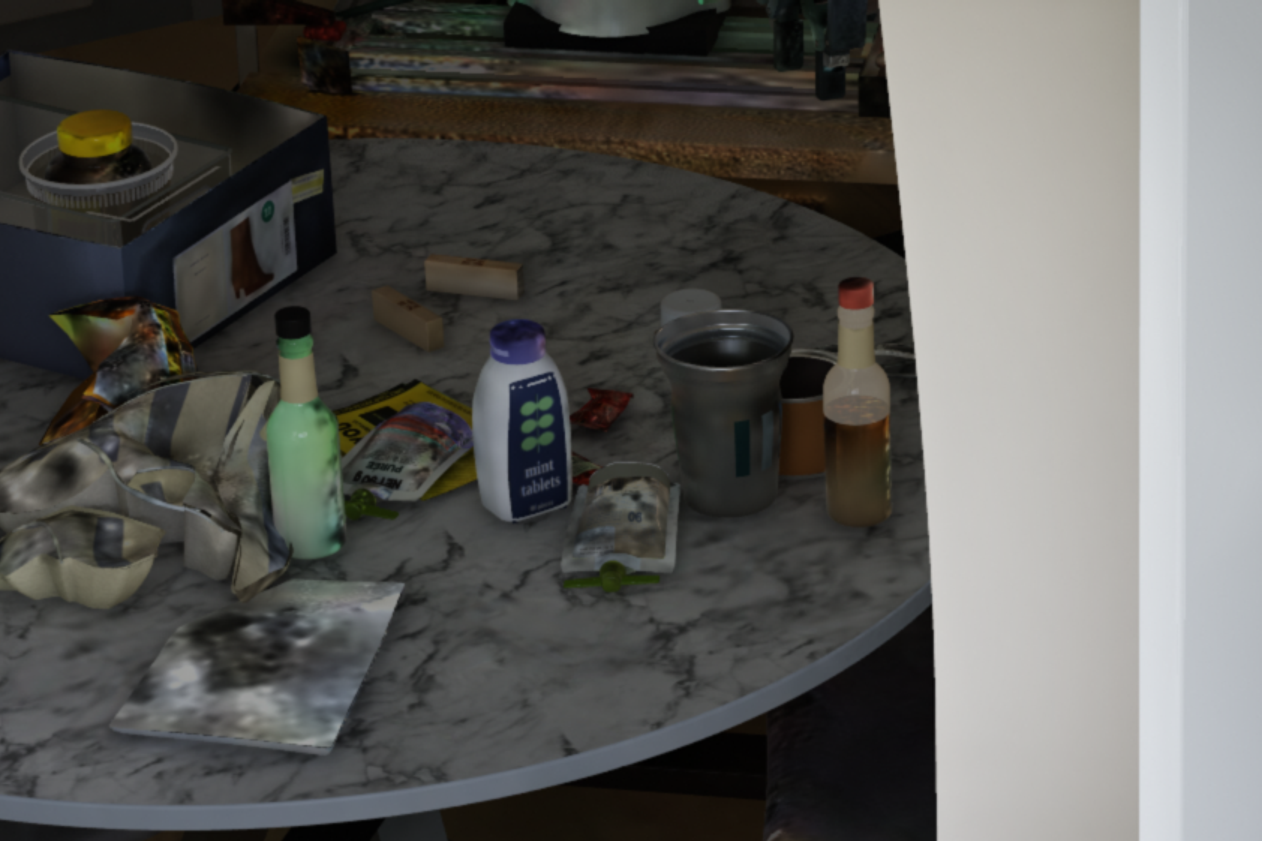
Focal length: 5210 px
The longest visible dimension of the grey cup at [735, 478] is 0.14 m.
For the white bottle at [522, 451], the width is 0.07 m.
Edge to edge, the green bottle at [305, 508] spans 0.05 m.
A gripper closing on the bottle at [858, 420] needs an opening of about 0.05 m.
